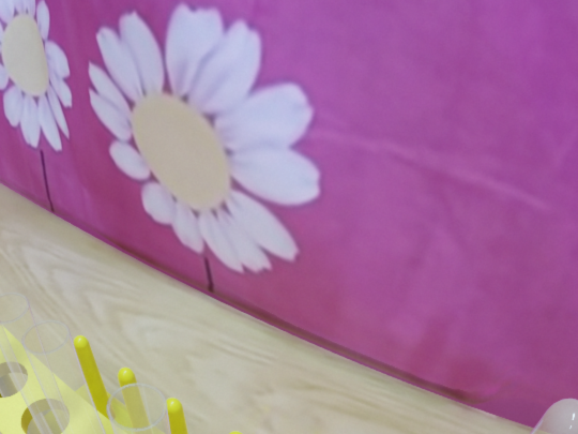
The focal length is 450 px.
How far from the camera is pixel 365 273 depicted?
253 millimetres

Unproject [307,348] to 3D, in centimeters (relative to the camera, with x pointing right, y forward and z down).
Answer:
(1.5, 32.0, 9.7)

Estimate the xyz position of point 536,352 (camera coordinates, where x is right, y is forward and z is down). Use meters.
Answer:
(0.161, 0.251, 0.088)

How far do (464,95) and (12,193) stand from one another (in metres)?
0.526

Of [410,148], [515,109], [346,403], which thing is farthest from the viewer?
[346,403]

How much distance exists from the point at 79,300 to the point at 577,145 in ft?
1.198

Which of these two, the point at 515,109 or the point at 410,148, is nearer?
the point at 515,109

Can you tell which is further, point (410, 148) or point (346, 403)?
point (346, 403)

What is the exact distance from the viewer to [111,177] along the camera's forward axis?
34.7cm

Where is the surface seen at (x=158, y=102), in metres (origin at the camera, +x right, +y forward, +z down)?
(-0.075, 0.246, -0.067)

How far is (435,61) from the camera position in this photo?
189 mm

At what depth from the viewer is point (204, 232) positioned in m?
0.305

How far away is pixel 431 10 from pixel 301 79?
7.3cm

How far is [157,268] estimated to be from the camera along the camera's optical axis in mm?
392

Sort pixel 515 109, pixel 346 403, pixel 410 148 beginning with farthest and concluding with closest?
pixel 346 403 → pixel 410 148 → pixel 515 109

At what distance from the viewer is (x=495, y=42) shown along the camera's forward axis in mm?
174

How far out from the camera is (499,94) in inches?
7.15

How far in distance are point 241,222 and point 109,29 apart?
14.2 centimetres

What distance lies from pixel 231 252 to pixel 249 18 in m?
0.157

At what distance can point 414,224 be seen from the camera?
227 mm

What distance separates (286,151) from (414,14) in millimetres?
96

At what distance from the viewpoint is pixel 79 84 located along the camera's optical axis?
0.309 meters
